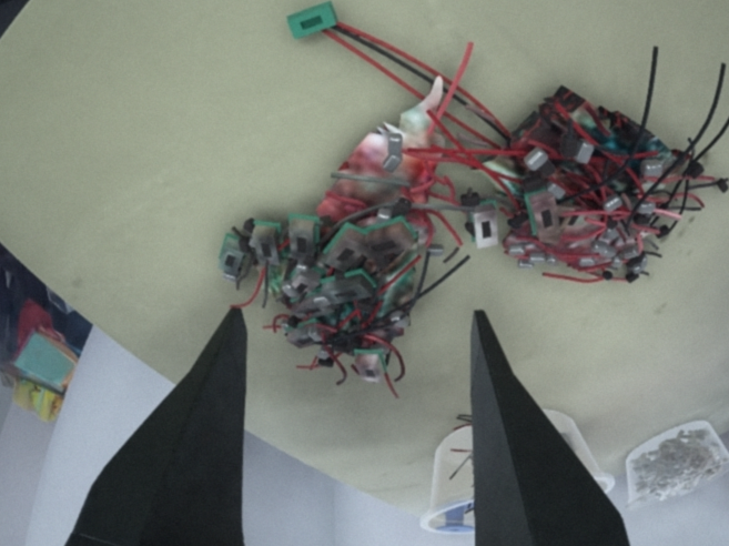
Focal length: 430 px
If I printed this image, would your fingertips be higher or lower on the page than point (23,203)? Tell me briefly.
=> In the image, the fingertips appear lower than point (23,203).
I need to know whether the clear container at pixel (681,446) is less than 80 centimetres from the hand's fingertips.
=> Yes
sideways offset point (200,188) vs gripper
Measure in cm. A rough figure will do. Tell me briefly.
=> I'd say 5 centimetres to the left.
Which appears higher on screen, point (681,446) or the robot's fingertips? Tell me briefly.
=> The robot's fingertips are higher in the shot.
